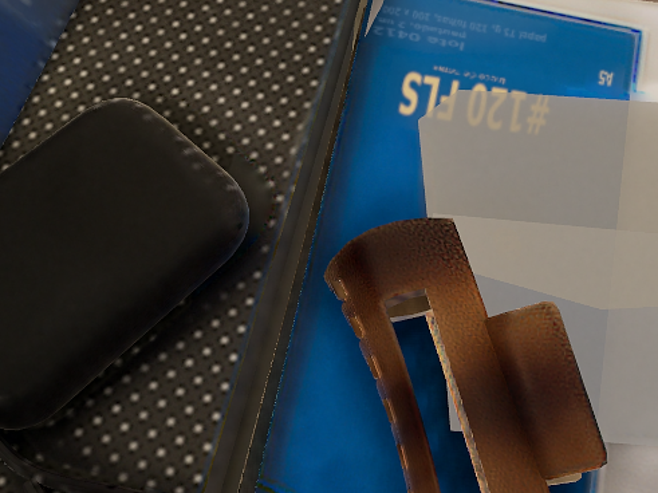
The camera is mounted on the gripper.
Q1. How much further from the lens than pixel x=35, y=284 is the translucent rectangular sheet at pixel x=643, y=205? Report lengths in centimeters. Use a full sentence.
A1. How much farther the translucent rectangular sheet at pixel x=643, y=205 is than pixel x=35, y=284 from the camera: 6.2 centimeters.

Q2. From the camera's point of view, which is nearer: pixel x=611, y=38 or pixel x=227, y=215? Use a full sentence.
A2. When pixel x=611, y=38 and pixel x=227, y=215 are compared by distance to the camera, the closer is pixel x=227, y=215.

Q3. Depth of the black power bank at pixel x=105, y=247 from the viewer? Report lengths in centimeters. Use a full sentence.
A3. In camera coordinates, the black power bank at pixel x=105, y=247 has a depth of 23.3 centimeters.

Q4. which one is more distant pixel x=528, y=50 or pixel x=248, y=369
Use a full sentence.
A4. Of pixel x=528, y=50 and pixel x=248, y=369, the camera is farther from pixel x=528, y=50.

Q5. how far between the black power bank at pixel x=105, y=247 and the translucent rectangular sheet at pixel x=643, y=205
Report lengths in centimeters. Use a full sentence.
A5. The Euclidean distance from the black power bank at pixel x=105, y=247 to the translucent rectangular sheet at pixel x=643, y=205 measures 16.0 centimeters.

Q6. Would you say pixel x=387, y=154 lies more than 20 centimeters from where the camera is? Answer yes or no.
A6. Yes

Q7. Looking at this photo, what's the depth of pixel x=401, y=263? Report lengths in centimeters. Use a full sentence.
A7. The scene depth at pixel x=401, y=263 is 24.9 centimeters.

